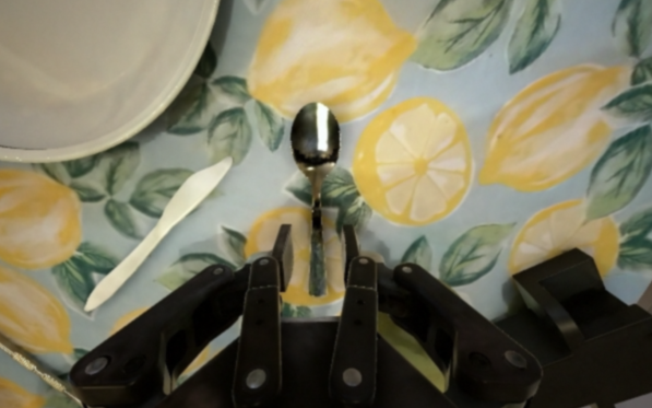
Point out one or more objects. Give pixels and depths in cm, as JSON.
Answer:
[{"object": "steel teaspoon", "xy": [316, 142], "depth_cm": 16.2}, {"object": "thin white utensil", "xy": [193, 185], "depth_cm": 17.5}]

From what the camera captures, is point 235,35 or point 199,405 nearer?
point 199,405

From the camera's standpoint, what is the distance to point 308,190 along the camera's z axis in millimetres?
177

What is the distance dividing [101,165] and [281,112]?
118 millimetres

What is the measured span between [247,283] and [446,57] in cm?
15.7

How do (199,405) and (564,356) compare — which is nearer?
(199,405)

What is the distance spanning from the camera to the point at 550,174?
0.17 metres

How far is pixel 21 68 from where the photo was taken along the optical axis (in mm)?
148

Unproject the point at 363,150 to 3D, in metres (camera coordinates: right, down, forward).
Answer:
(0.023, -0.033, 0.169)

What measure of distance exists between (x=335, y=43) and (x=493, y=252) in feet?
0.55

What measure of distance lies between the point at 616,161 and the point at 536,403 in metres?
0.16

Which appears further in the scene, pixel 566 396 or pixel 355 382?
pixel 566 396

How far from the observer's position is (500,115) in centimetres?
16.2

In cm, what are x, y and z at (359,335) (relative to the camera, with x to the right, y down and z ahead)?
(1.0, 4.0, 8.4)

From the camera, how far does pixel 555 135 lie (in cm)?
16.5

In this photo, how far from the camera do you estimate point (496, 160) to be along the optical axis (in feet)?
0.56

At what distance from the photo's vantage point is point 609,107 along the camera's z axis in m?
0.16

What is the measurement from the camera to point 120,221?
185 mm
